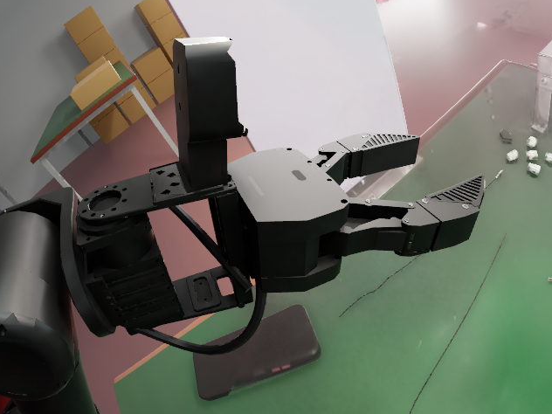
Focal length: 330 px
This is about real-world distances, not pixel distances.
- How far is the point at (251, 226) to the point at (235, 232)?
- Around 18 mm.
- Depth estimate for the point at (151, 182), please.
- Around 180 mm.
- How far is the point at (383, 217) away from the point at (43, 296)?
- Around 208 mm.
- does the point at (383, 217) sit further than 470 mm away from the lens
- Nope.
